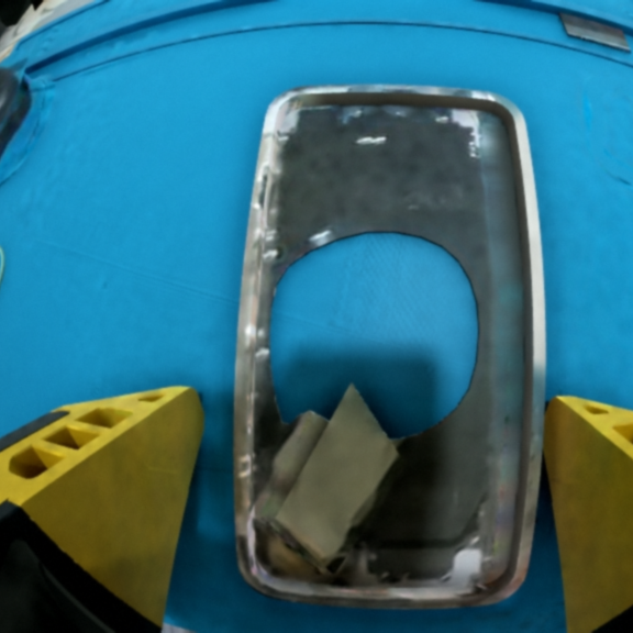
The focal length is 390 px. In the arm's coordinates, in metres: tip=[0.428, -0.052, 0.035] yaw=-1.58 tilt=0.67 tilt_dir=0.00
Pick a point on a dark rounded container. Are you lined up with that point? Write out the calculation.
Dark rounded container: pixel (14, 108)
Where the gripper would land if lowered vertically: (369, 411)
Error right in the picture ≈ -0.162 m
Error up in the picture ≈ 0.114 m
Picture right, in the arm's axes = (cos(yaw), sin(yaw)) = (cos(-1.58), sin(-1.58)) = (-0.009, -1.000)
Picture up, in the arm's axes = (-sin(yaw), cos(yaw)) = (1.000, -0.009)
Move = error right * picture right + error up * picture up = -0.162 * (-0.009, -1.000) + 0.114 * (1.000, -0.009) = (0.115, 0.161) m
Target = tip + move = (0.428, -0.052) + (0.115, 0.161) = (0.543, 0.109) m
Distance to move = sqrt(0.115^2 + 0.161^2) = 0.198 m
Lined up (within 0.02 m)? 0.198 >= 0.02, so no
